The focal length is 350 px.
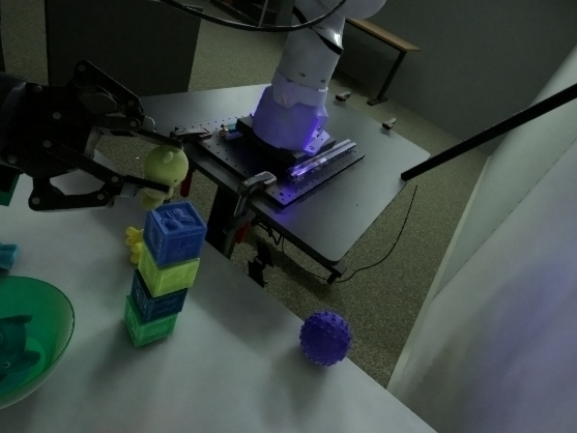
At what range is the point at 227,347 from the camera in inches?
21.88

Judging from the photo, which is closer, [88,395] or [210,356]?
[88,395]

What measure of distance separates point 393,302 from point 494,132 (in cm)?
110.8

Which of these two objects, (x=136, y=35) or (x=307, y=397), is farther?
(x=136, y=35)

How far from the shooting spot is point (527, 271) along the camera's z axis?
858mm

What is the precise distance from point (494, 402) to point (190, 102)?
0.936 meters

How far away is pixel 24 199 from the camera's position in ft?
2.095

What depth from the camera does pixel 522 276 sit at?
0.872 m

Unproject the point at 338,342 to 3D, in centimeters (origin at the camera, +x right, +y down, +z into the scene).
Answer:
(7.7, 19.4, 54.2)

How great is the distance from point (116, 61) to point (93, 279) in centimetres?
177.0

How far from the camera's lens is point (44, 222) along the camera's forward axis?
61.7cm

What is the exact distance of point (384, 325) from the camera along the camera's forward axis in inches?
62.13

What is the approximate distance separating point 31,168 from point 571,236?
0.966m

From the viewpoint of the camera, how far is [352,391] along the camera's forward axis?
0.571 meters

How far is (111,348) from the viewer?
49.8 centimetres

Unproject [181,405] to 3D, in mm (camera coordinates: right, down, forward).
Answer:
(-140, 249, 473)

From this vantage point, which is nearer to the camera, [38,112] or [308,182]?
[38,112]
